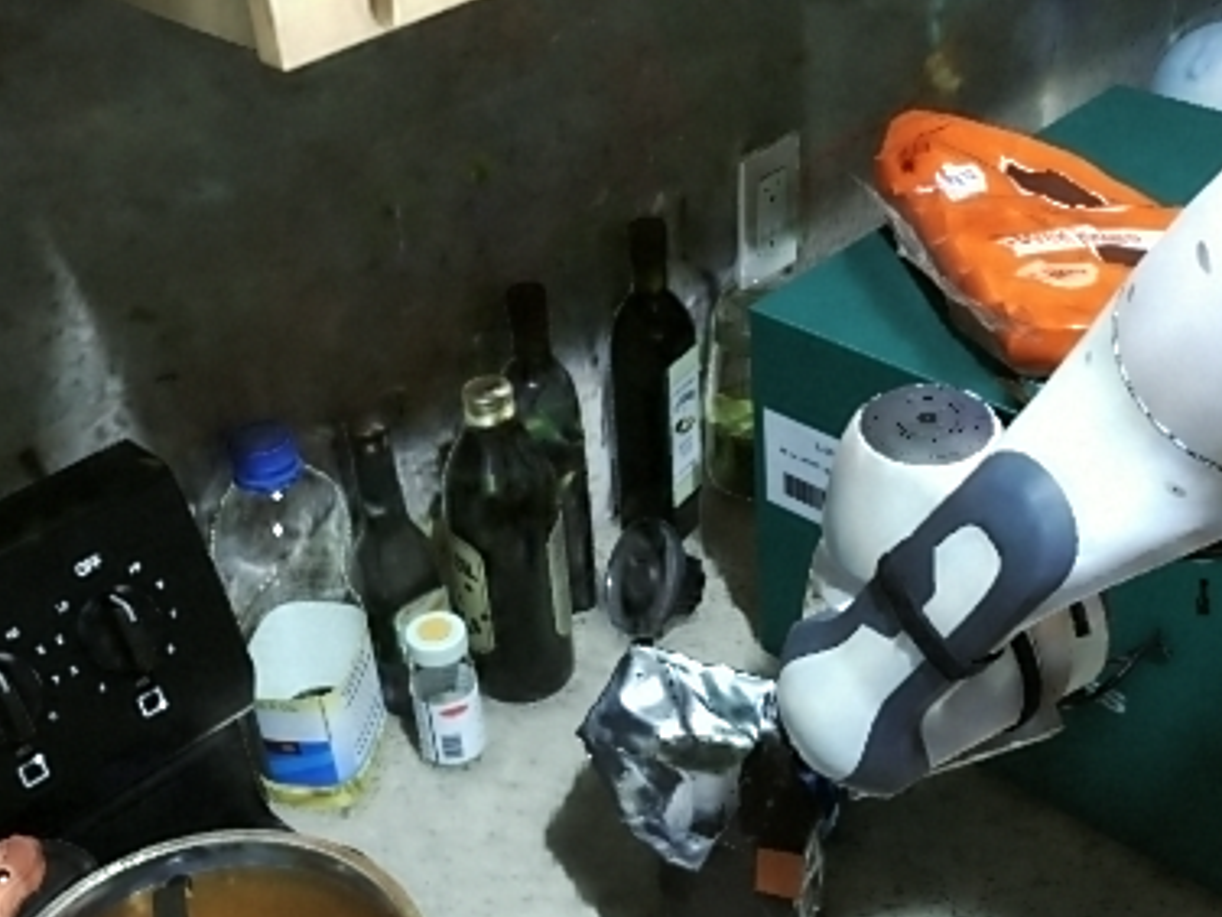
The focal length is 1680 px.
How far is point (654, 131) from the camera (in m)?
1.257
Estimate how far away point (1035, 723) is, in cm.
97.5
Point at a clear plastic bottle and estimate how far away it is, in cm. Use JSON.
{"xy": [300, 580], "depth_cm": 105.6}
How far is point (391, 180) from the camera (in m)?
1.101
